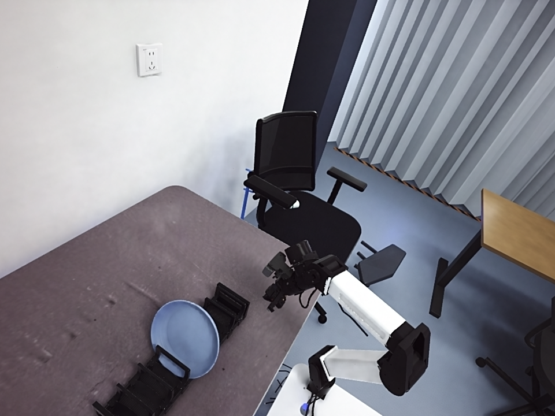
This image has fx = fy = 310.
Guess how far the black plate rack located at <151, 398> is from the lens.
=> 29.9 inches
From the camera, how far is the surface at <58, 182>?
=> 38.0 inches
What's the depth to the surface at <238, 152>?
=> 72.6 inches
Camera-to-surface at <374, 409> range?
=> 61.3 inches
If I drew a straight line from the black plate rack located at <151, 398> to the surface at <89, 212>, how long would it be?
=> 25.8 inches
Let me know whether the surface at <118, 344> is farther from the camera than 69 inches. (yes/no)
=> no
